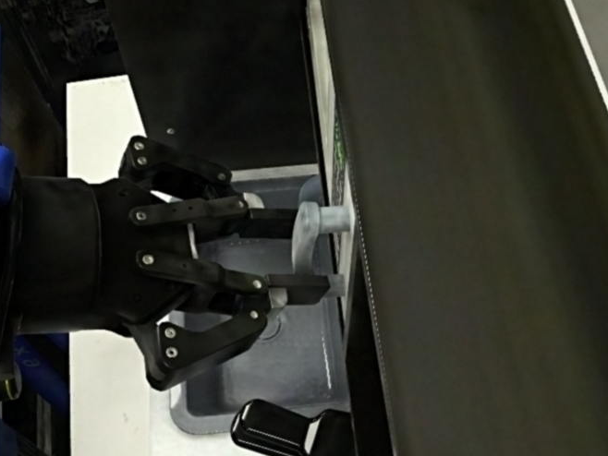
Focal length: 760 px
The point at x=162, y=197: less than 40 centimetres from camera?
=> nope
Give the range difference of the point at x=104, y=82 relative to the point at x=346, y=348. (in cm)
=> ~108 centimetres
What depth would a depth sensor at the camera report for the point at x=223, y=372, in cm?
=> ~75 centimetres
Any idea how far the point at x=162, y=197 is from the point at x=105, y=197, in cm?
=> ~40 centimetres
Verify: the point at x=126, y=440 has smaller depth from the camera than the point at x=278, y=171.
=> nope
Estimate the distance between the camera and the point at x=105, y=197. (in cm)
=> ~38 centimetres
